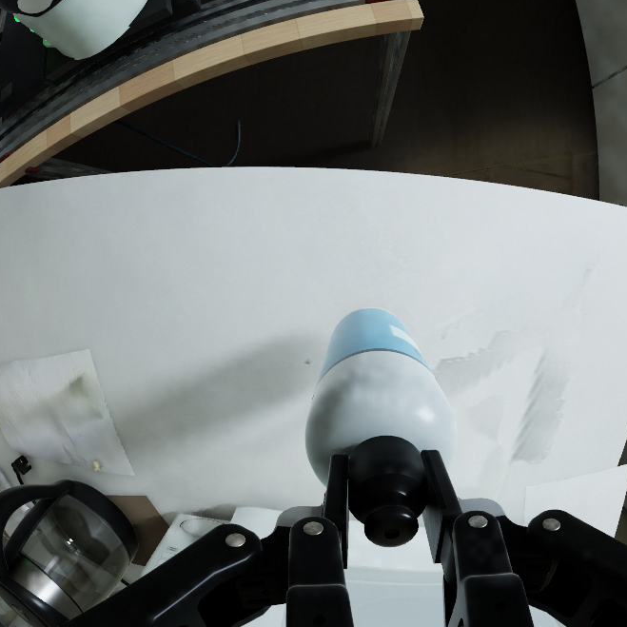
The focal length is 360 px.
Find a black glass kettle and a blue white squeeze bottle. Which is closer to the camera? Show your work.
Black glass kettle: pixel (58, 561), depth ≈ 22.9 cm
Blue white squeeze bottle: pixel (372, 398), depth ≈ 12.3 cm
Depths: 12.3 < 22.9
Answer: blue white squeeze bottle
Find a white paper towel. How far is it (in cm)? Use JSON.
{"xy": [74, 433], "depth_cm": 35.5}
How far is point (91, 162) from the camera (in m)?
1.014
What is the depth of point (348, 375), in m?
0.138
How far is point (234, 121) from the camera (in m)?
1.009
